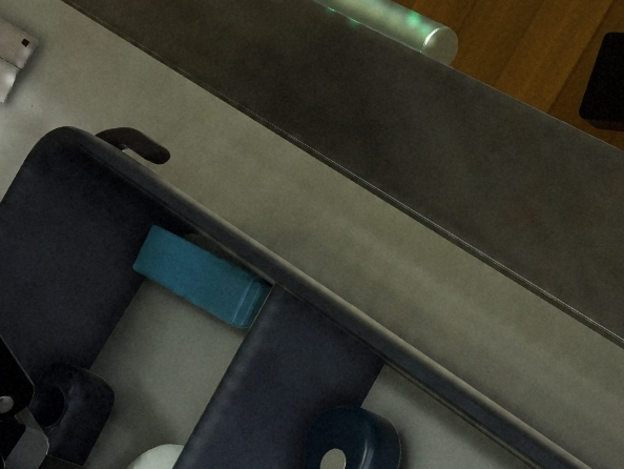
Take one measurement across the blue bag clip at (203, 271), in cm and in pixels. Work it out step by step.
True size: about 1.4 cm
Endpoints: (189, 300), (213, 254)
Size in pixels = sqrt((213 - 189)^2 + (300 - 254)^2) = 52 px
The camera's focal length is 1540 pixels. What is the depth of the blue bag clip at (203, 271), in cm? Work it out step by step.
Depth = focal length * true size / size in pixels = 1540 * 1.4 / 52 = 41.5 cm
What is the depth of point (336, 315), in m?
0.333
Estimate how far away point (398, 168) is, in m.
0.192
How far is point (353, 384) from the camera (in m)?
0.380
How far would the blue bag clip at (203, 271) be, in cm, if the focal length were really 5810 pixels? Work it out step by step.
Depth = focal length * true size / size in pixels = 5810 * 1.4 / 52 = 156.4 cm
